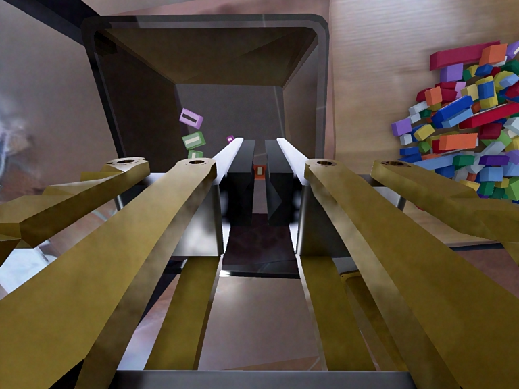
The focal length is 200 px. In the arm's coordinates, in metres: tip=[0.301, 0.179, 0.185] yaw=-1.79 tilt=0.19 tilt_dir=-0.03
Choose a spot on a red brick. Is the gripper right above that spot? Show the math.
Red brick: pixel (491, 133)
Spot straight below the gripper: (263, 151)
Error right in the picture ≈ 0.262 m
Error up in the picture ≈ 0.024 m
Picture right, in the arm's axes = (cos(yaw), sin(yaw)) = (cos(-1.79), sin(-1.79)) = (-0.217, -0.976)
Picture up, in the arm's axes = (-sin(yaw), cos(yaw)) = (0.976, -0.217)
Move = error right * picture right + error up * picture up = 0.262 * (-0.217, -0.976) + 0.024 * (0.976, -0.217) = (-0.033, -0.261) m
Goal = tip + move = (0.301, 0.179) + (-0.033, -0.261) = (0.268, -0.082) m
Distance to move = sqrt((-0.033)^2 + (-0.261)^2) = 0.263 m
Lined up (within 0.02 m)? 0.263 >= 0.02, so no
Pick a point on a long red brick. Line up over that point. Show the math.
Long red brick: pixel (467, 123)
Spot straight below the gripper: (263, 151)
Error right in the picture ≈ 0.232 m
Error up in the picture ≈ 0.033 m
Picture right, in the arm's axes = (cos(yaw), sin(yaw)) = (cos(-1.79), sin(-1.79)) = (-0.217, -0.976)
Picture up, in the arm's axes = (-sin(yaw), cos(yaw)) = (0.976, -0.217)
Move = error right * picture right + error up * picture up = 0.232 * (-0.217, -0.976) + 0.033 * (0.976, -0.217) = (-0.018, -0.234) m
Goal = tip + move = (0.301, 0.179) + (-0.018, -0.234) = (0.283, -0.055) m
Distance to move = sqrt((-0.018)^2 + (-0.234)^2) = 0.235 m
Lined up to begin with (within 0.02 m)? 0.235 >= 0.02, so no
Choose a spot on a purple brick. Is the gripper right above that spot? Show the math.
Purple brick: pixel (497, 159)
Spot straight below the gripper: (263, 151)
Error right in the picture ≈ 0.267 m
Error up in the picture ≈ -0.005 m
Picture right, in the arm's axes = (cos(yaw), sin(yaw)) = (cos(-1.79), sin(-1.79)) = (-0.217, -0.976)
Picture up, in the arm's axes = (-sin(yaw), cos(yaw)) = (0.976, -0.217)
Move = error right * picture right + error up * picture up = 0.267 * (-0.217, -0.976) + (-0.005) * (0.976, -0.217) = (-0.063, -0.260) m
Goal = tip + move = (0.301, 0.179) + (-0.063, -0.260) = (0.238, -0.081) m
Distance to move = sqrt((-0.063)^2 + (-0.260)^2) = 0.268 m
Lined up (within 0.02 m)? 0.268 >= 0.02, so no
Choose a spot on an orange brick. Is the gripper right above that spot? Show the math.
Orange brick: pixel (432, 96)
Spot straight below the gripper: (263, 151)
Error right in the picture ≈ 0.184 m
Error up in the picture ≈ 0.061 m
Picture right, in the arm's axes = (cos(yaw), sin(yaw)) = (cos(-1.79), sin(-1.79)) = (-0.217, -0.976)
Picture up, in the arm's axes = (-sin(yaw), cos(yaw)) = (0.976, -0.217)
Move = error right * picture right + error up * picture up = 0.184 * (-0.217, -0.976) + 0.061 * (0.976, -0.217) = (0.020, -0.193) m
Goal = tip + move = (0.301, 0.179) + (0.020, -0.193) = (0.321, -0.014) m
Distance to move = sqrt(0.020^2 + (-0.193)^2) = 0.194 m
Lined up (within 0.02 m)? 0.194 >= 0.02, so no
